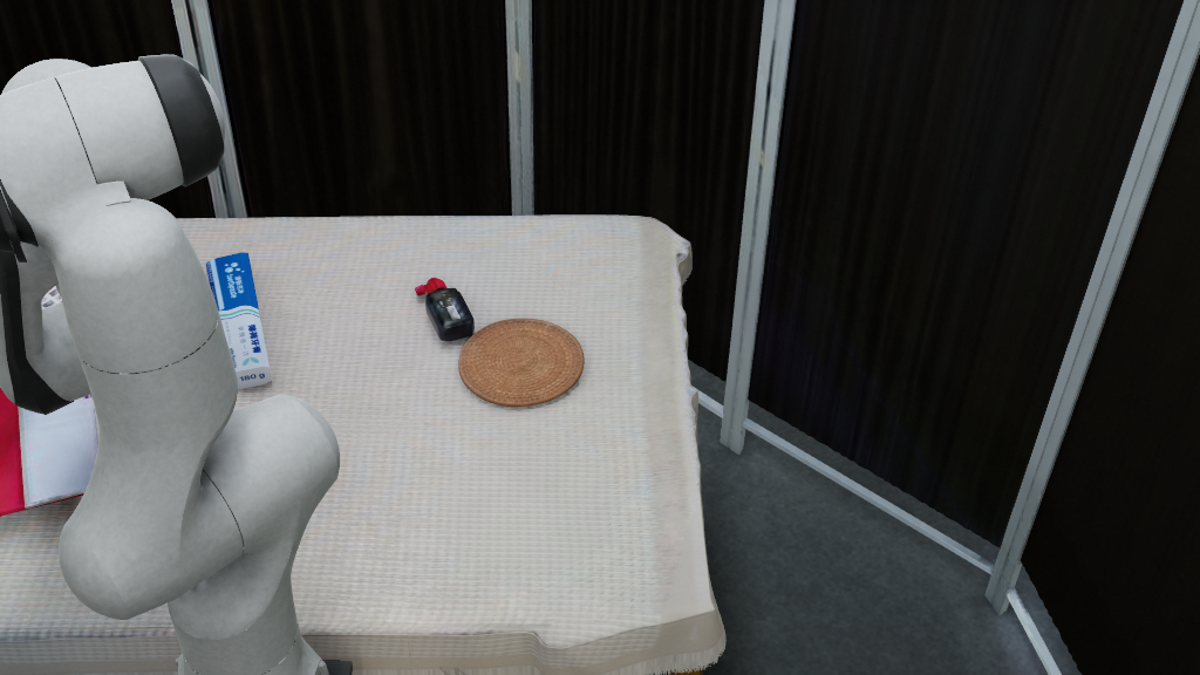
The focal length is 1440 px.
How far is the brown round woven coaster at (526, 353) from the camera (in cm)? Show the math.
True size ≈ 16.1 cm
Edges: (458, 362), (584, 362)
Apparent size = 584 - 458 = 126 px
Depth = focal length * true size / apparent size = 1440 * 16.1 / 126 = 184.0 cm
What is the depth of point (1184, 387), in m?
1.834
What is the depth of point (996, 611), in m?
2.475
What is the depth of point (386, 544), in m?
1.642
